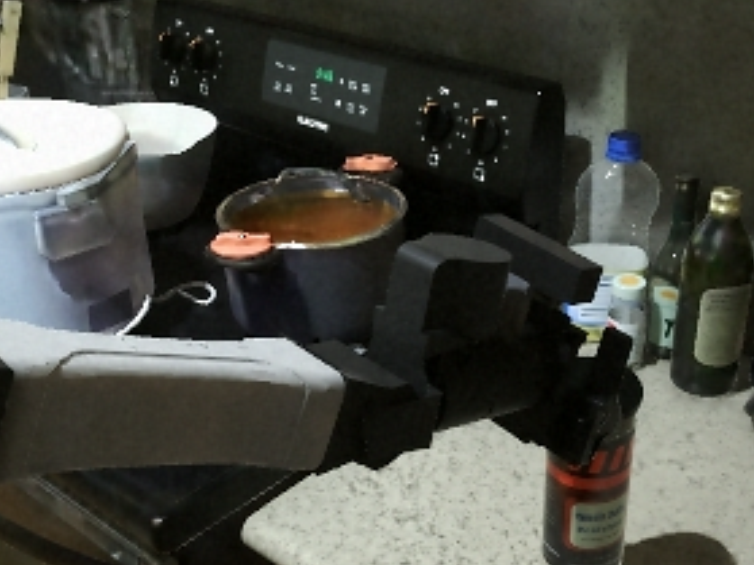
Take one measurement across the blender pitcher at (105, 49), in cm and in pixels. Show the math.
Actual span ≈ 15.3 cm
Opposite edges: (57, 53), (151, 47)
Apparent span = √((151 - 57)² + (53 - 47)²) = 94 px
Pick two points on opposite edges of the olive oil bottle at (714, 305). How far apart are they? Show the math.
Actual span ≈ 8.0 cm
Opposite edges: (678, 300), (748, 310)
Apparent span = √((748 - 678)² + (310 - 300)²) = 71 px
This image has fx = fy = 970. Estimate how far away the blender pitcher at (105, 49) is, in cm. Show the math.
Depth = focal length · actual span / apparent span = 970 · 15.3 / 94 = 157.9 cm
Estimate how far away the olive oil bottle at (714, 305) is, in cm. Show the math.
Depth = focal length · actual span / apparent span = 970 · 8.0 / 71 = 109.3 cm
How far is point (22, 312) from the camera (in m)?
1.05
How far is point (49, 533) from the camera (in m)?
1.04
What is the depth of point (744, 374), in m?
1.21
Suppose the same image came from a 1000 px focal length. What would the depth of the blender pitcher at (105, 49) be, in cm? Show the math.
Depth = focal length · actual span / apparent span = 1000 · 15.3 / 94 = 162.8 cm
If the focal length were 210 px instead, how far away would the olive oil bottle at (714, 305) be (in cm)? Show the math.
Depth = focal length · actual span / apparent span = 210 · 8.0 / 71 = 23.7 cm
